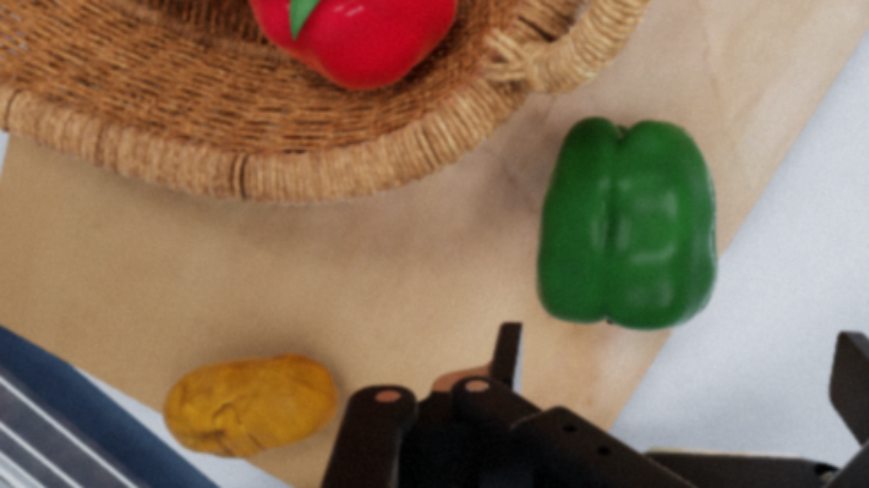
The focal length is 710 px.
(1) Could you tell me whether the yellow vegetable seen at <208, 413> would fit into a gap 1 inch wide? Format: JSON
Solution: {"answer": false}
(2) Could you tell me whether the green bell pepper seen at <614, 192> would fit into a gap 4 inches wide? Format: JSON
Solution: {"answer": true}
(3) Please estimate the real-world length of the yellow vegetable seen at <208, 413>, taking its longest visible dimension. Report lengths in inches. Format: JSON
Solution: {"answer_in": 3.4}
(4) camera to the yellow vegetable seen at <208, 413> distance pls
Report lengths in inches. Format: JSON
Solution: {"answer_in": 13.7}
